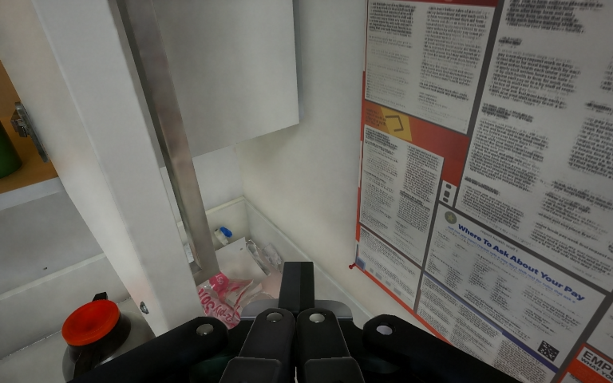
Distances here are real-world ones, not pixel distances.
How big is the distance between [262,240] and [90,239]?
0.41 meters

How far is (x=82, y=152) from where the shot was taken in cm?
14.2

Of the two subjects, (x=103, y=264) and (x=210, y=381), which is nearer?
(x=210, y=381)

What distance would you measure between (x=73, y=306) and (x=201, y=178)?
412mm

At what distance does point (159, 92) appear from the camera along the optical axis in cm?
17.3

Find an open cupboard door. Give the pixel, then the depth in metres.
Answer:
[68, 79], 0.105 metres

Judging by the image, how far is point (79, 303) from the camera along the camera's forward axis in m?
0.82

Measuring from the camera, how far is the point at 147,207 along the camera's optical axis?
139 millimetres

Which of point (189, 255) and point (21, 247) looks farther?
point (189, 255)

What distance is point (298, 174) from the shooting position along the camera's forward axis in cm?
68.5

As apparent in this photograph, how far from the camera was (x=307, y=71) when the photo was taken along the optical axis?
54.0cm

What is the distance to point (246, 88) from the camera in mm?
498

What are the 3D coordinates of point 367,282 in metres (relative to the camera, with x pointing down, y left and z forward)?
(0.159, -0.107, 0.619)

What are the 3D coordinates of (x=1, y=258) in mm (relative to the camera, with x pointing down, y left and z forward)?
(132, 604, 697)

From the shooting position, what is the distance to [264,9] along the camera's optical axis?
464 millimetres

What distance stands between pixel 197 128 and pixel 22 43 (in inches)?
13.26

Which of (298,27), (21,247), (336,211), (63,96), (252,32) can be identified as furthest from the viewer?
(21,247)

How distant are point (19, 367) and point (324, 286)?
670mm
